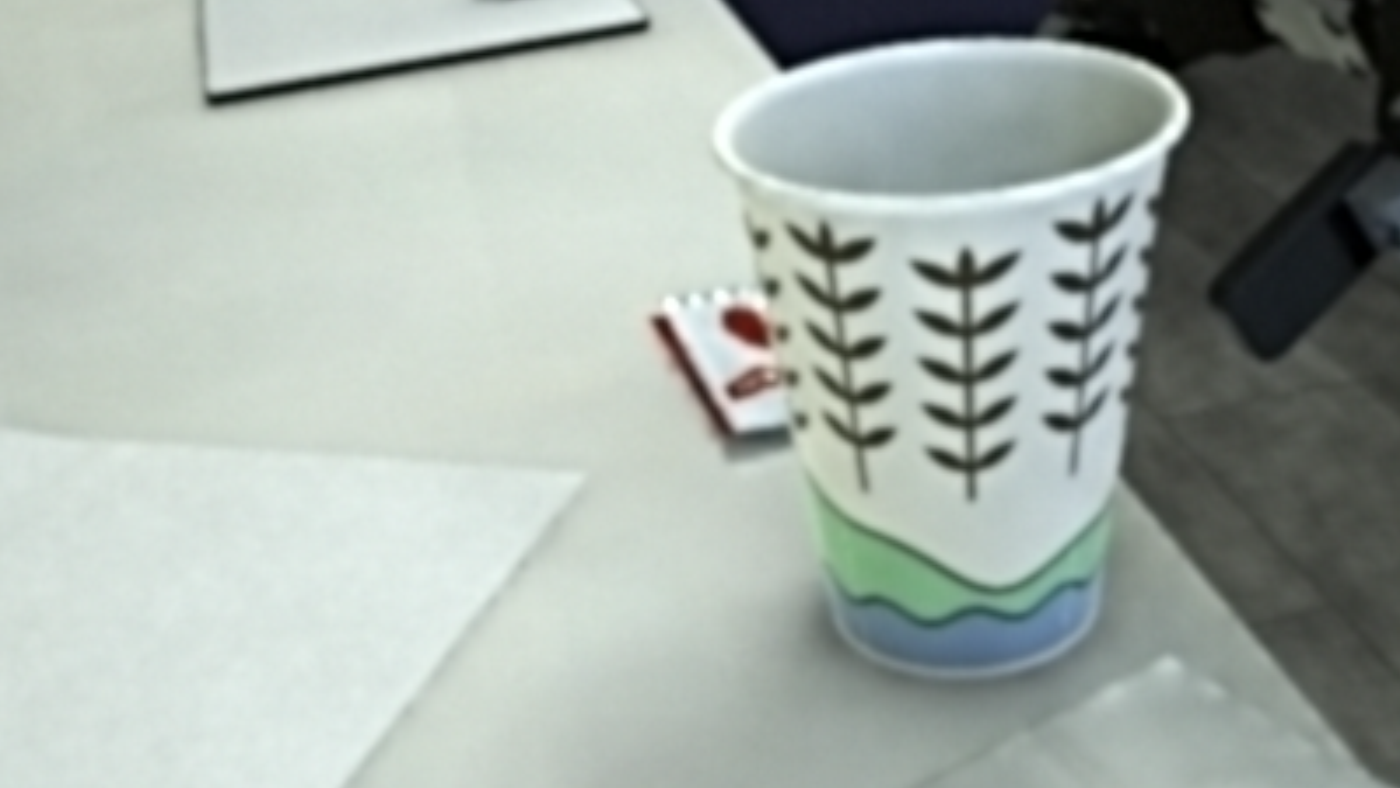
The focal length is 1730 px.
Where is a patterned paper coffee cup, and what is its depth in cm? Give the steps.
Pixel: (985, 534)
Opposite edges: (948, 42), (948, 675)
Apparent span = 675 - 42 = 633 px
Real span ≈ 13.4 cm
Depth = focal length * real span / apparent span = 1730 * 13.4 / 633 = 36.6 cm
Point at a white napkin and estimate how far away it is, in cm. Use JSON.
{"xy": [19, 649], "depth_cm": 41.1}
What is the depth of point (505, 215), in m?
0.62
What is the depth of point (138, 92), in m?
0.78
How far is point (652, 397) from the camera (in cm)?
49.4
